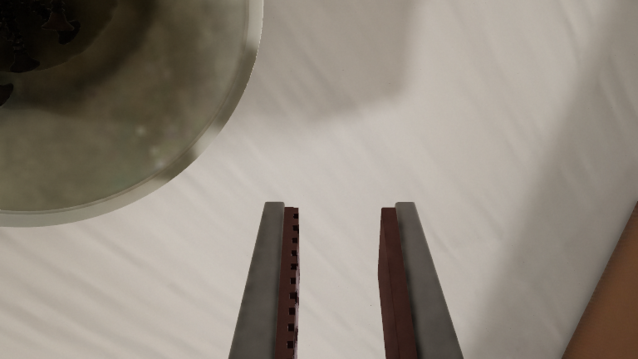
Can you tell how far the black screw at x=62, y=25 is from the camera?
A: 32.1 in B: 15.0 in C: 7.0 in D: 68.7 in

C

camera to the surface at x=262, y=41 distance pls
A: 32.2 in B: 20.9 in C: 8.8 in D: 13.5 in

C

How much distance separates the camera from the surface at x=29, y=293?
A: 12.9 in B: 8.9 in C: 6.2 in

B

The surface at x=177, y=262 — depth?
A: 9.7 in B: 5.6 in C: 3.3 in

A

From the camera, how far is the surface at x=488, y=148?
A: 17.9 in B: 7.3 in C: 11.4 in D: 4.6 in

C

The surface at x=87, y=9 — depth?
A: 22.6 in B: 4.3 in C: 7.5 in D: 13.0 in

C

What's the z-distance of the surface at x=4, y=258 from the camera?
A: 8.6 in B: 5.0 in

A

